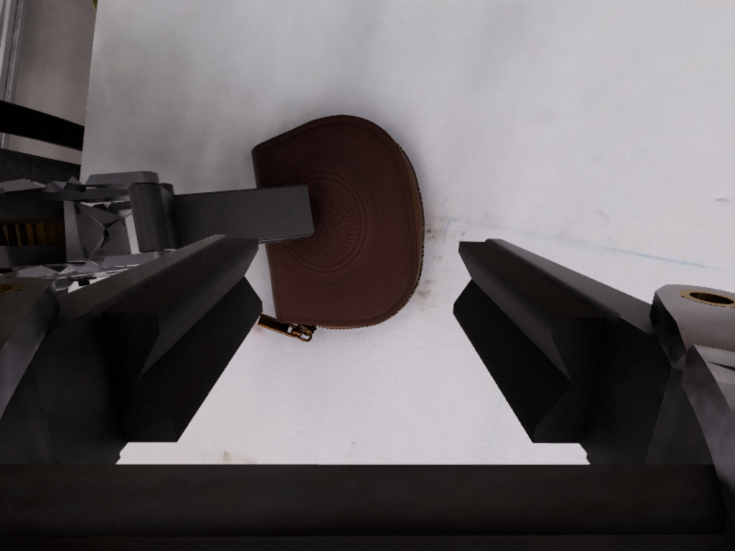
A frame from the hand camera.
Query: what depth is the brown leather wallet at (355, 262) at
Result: I'd say 19.2cm.
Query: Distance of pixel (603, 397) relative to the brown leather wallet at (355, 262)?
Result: My estimate is 14.6cm.
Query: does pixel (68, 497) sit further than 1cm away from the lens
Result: Yes
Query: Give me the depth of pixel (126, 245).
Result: Estimated at 18.6cm.
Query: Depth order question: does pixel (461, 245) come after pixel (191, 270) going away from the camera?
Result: Yes
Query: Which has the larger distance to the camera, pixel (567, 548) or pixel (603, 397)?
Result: Pixel (603, 397), by depth.
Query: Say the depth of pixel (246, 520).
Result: I'd estimate 2.2cm.
